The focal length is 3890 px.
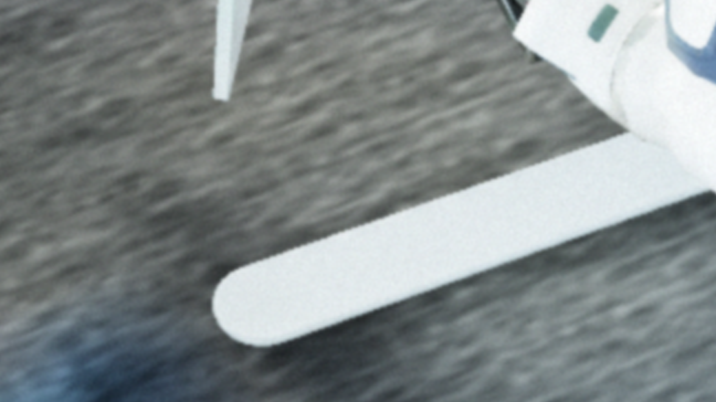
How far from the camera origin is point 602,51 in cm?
204.7

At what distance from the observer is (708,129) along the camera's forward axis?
198.9 cm

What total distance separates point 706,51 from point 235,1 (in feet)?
1.10

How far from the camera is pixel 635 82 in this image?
203.9 centimetres

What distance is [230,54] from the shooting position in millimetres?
2229

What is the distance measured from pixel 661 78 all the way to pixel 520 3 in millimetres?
163

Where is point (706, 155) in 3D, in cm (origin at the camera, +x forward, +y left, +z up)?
(199.5, -17.8, 2.3)

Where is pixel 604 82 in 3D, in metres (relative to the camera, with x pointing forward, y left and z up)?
(2.055, -0.130, 0.062)

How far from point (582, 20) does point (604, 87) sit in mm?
41

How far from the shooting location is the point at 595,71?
6.729 feet

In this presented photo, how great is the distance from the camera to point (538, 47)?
80.19 inches

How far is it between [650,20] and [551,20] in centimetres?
5.3

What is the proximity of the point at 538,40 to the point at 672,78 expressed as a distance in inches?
2.93

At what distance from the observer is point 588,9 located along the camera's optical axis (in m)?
2.04

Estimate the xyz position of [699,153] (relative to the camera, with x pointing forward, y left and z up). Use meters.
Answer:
(1.999, -0.175, 0.024)

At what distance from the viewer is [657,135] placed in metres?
2.05

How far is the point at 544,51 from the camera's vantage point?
6.688 feet
